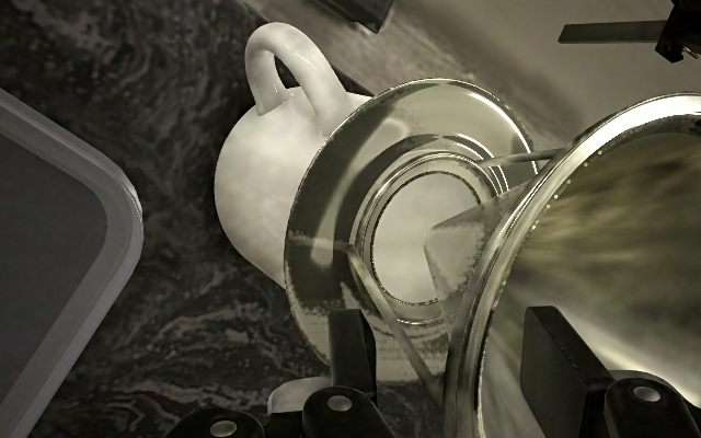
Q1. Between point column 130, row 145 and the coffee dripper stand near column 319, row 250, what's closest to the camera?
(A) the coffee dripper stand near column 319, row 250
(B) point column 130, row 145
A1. A

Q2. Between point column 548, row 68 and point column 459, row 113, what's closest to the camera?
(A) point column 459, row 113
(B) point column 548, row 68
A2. A

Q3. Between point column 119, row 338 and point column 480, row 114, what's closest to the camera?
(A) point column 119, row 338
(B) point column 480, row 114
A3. B

